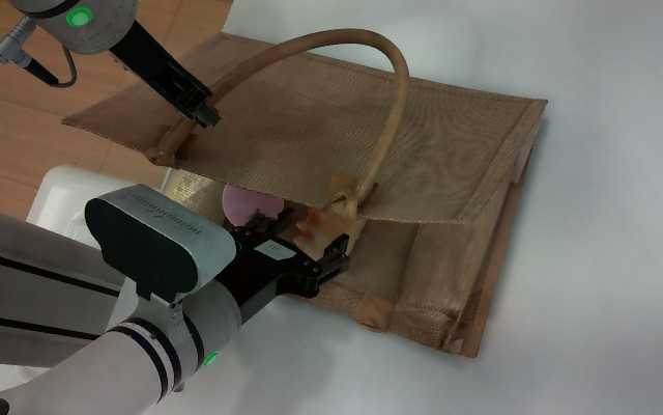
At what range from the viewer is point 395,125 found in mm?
506

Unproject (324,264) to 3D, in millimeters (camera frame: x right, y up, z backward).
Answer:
(-6, -48, -573)

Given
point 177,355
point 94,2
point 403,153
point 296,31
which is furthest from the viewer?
point 296,31

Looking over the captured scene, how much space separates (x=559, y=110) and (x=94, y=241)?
0.884 metres

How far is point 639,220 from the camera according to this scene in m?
0.627

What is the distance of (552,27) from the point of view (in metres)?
0.701

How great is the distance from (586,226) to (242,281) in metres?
0.332

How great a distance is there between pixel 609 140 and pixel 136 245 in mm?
463

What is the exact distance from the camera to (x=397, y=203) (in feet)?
1.654

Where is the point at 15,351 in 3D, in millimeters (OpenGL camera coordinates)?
(-439, -199, -940)

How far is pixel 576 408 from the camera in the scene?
0.598 m

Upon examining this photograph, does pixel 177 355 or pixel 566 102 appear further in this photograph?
pixel 566 102

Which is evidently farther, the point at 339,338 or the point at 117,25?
the point at 339,338

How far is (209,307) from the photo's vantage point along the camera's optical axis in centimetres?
47.3

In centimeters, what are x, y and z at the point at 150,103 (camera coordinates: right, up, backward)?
(-16.6, 9.6, -62.4)

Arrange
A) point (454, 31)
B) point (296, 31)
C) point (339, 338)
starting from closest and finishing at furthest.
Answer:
point (339, 338)
point (454, 31)
point (296, 31)

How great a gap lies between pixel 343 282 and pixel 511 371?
0.180 m

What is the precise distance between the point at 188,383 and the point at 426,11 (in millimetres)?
471

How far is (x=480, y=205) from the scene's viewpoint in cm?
47.5

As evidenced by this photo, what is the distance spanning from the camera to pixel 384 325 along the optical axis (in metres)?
0.657

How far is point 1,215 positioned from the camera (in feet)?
2.846

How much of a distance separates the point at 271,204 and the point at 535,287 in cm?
26.5

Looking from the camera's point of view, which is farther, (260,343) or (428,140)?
(260,343)
